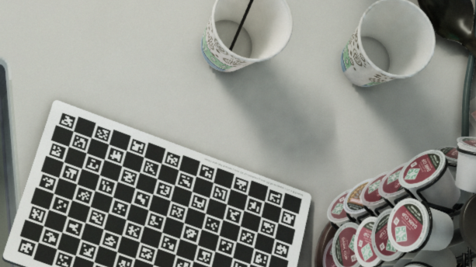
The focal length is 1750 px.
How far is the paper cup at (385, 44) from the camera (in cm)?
190.5
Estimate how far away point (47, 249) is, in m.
1.768
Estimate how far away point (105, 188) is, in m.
1.830
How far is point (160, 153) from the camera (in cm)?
187.7
